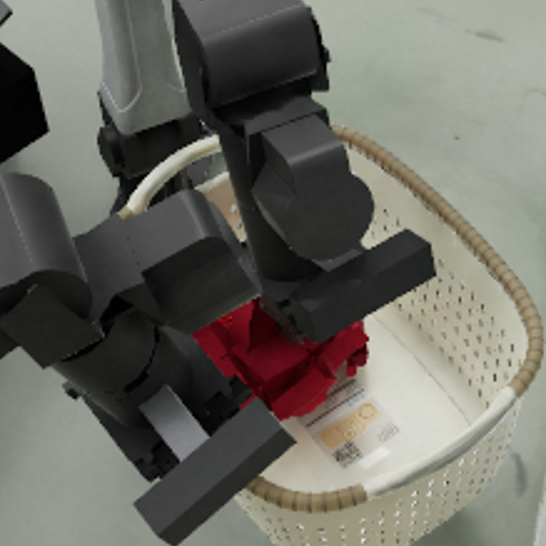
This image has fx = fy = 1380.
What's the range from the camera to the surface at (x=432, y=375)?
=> 104.8 cm.
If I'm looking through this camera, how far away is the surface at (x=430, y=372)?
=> 105.0 cm.
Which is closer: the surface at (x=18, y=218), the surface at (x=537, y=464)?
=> The surface at (x=18, y=218).
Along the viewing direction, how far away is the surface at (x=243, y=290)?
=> 73.3 cm.
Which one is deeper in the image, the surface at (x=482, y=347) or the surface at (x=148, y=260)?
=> The surface at (x=482, y=347).
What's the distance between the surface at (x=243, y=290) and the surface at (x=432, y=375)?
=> 35.1 cm.
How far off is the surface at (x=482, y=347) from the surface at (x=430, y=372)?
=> 6.9 cm.
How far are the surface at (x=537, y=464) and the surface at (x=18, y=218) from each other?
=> 59.9 cm.
